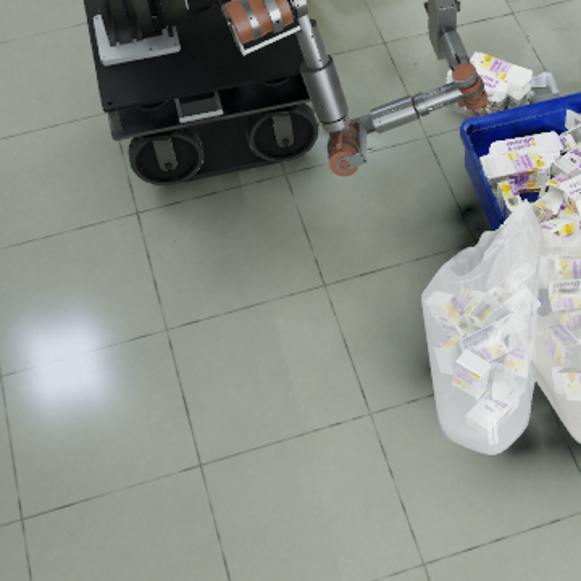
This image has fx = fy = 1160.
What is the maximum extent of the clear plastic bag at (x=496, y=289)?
Roughly 0.49 meters.
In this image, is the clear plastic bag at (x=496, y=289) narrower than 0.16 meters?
No.
